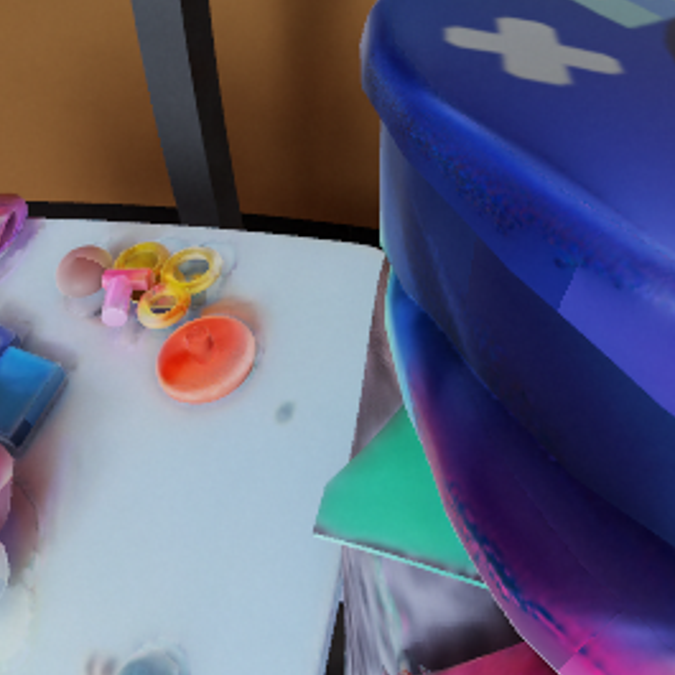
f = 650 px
Question: Quick one: depth of the spot at column 525, row 495?
A) 5.7 centimeters
B) 43.1 centimeters
C) 11.2 centimeters
D) 22.0 centimeters
Answer: C

Question: How far is the orange toy lid at column 192, row 360 from where the picture was taken?
A) 56.0 centimeters
B) 20.0 centimeters
C) 12.0 centimeters
D) 33.5 centimeters
Answer: D

Question: In this image, which is closer: the spot at column 571, row 235 or the spot at column 258, row 75?
A) the spot at column 258, row 75
B) the spot at column 571, row 235
Answer: B

Question: Depth of the spot at column 258, row 118 from the viewer?
A) 79.9 centimeters
B) 40.5 centimeters
C) 157.3 centimeters
Answer: A

Question: Let me know the depth of the spot at column 635, row 128.
A) 6.7 centimeters
B) 3.0 centimeters
C) 10.1 centimeters
D) 4.5 centimeters
Answer: C

Question: Depth estimate for the spot at column 52, row 77, please.
A) 81.5 centimeters
B) 168.5 centimeters
Answer: A

Question: Does the spot at column 100, row 92 lie beyond 40 centimeters of the camera?
A) Yes
B) No
Answer: A

